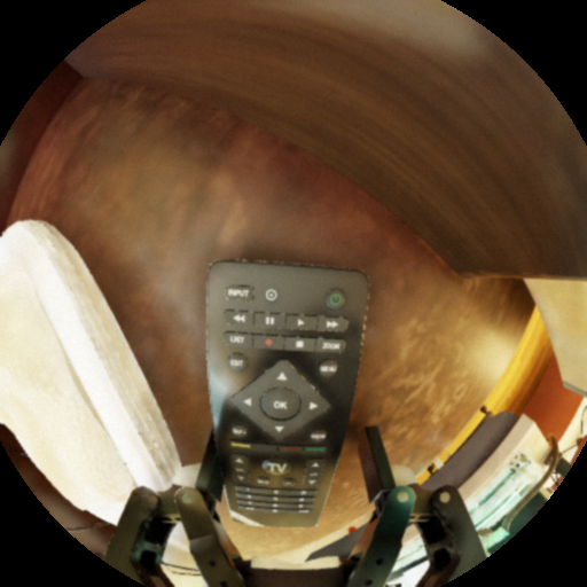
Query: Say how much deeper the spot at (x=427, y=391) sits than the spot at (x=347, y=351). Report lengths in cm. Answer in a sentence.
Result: The front-to-back separation from the spot at (x=347, y=351) back to the spot at (x=427, y=391) is 3.2 centimeters.
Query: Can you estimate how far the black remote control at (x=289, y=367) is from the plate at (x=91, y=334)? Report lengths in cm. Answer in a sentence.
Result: The black remote control at (x=289, y=367) lies at a distance from the plate at (x=91, y=334) of about 8.2 centimeters.
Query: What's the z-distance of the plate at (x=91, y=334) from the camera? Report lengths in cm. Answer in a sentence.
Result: From the viewpoint of this photo, the plate at (x=91, y=334) is 6.5 centimeters away.
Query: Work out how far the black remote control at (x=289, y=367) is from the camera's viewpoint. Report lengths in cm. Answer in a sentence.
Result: From where the picture was taken, the black remote control at (x=289, y=367) is about 7.4 centimeters away.
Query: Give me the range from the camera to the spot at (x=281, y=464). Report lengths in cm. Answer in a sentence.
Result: The range from the camera to the spot at (x=281, y=464) is 7.9 centimeters.
